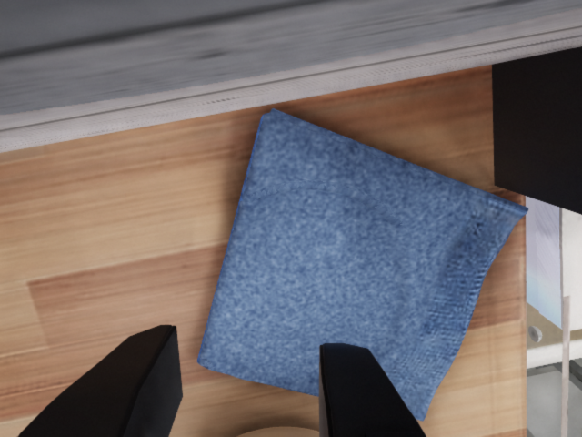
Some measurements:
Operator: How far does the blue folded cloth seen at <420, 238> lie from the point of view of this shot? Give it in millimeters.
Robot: ~145 mm.
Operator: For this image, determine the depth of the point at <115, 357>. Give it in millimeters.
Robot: ~88 mm.
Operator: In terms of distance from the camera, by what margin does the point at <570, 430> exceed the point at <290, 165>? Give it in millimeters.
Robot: ~485 mm.
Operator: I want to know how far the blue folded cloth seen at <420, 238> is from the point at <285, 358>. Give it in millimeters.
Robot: ~72 mm.
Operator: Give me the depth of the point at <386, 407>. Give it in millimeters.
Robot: ~76 mm.
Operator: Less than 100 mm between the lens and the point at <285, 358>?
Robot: No.
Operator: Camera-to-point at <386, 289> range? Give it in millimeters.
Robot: ~153 mm.
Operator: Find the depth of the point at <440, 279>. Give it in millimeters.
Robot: ~152 mm.
